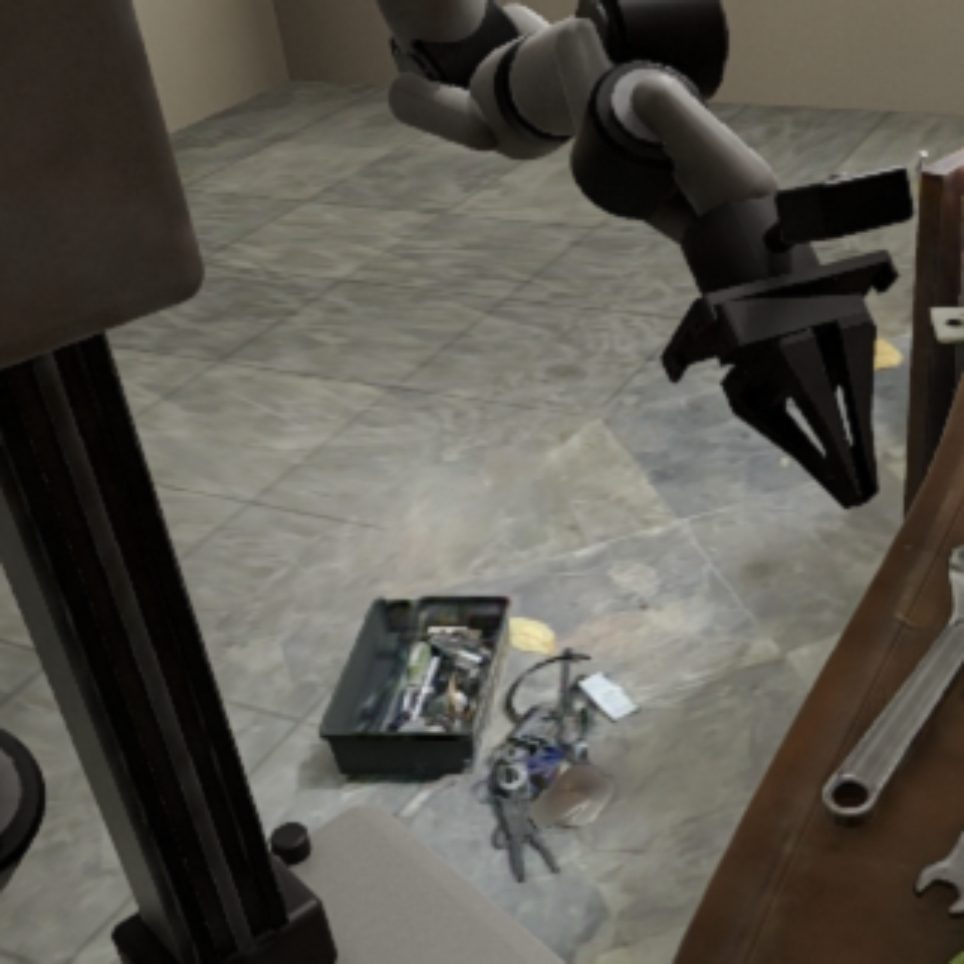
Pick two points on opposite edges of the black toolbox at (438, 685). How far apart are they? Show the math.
Physical span ~ 22.1 cm
Endpoints: (337, 685), (499, 685)
Apparent span = 499 - 337 = 162 px
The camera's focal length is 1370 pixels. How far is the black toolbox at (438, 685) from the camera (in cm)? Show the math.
Distance from the camera = focal length * physical span / apparent span = 1370 * 22.1 / 162 = 186.9 cm
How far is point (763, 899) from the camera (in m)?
0.477
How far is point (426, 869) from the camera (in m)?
1.426
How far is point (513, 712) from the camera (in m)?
1.919
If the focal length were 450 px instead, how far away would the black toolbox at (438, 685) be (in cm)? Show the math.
Distance from the camera = focal length * physical span / apparent span = 450 * 22.1 / 162 = 61.4 cm
